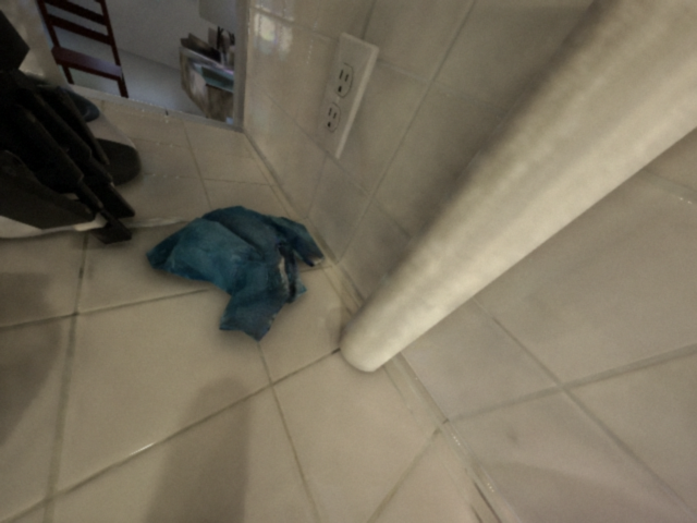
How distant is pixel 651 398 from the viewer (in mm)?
109

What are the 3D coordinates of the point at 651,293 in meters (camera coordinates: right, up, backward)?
(0.157, -0.017, -0.105)

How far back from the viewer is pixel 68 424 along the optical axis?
120 millimetres

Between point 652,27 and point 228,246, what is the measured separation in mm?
262

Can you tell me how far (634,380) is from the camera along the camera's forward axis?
0.113m

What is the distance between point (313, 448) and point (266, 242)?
195mm

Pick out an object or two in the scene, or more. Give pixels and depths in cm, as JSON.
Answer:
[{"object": "tall white paper roll", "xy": [603, 65], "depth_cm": 6.7}, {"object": "blue cloth", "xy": [208, 242], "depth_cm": 19.8}]

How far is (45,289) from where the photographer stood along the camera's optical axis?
0.520ft

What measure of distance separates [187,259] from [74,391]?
0.356ft

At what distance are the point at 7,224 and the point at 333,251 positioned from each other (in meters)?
0.302

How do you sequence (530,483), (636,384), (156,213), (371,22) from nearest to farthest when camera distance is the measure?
(636,384), (530,483), (371,22), (156,213)

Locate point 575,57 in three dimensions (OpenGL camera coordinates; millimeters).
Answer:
(81, 73, -73)

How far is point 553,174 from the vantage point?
0.082 metres

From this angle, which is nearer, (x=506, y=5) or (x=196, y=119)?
(x=506, y=5)

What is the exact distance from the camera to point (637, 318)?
10.9 centimetres

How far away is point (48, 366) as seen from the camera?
13.3 cm

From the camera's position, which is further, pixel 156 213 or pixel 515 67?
pixel 156 213

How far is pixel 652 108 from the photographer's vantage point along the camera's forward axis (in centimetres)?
6.5
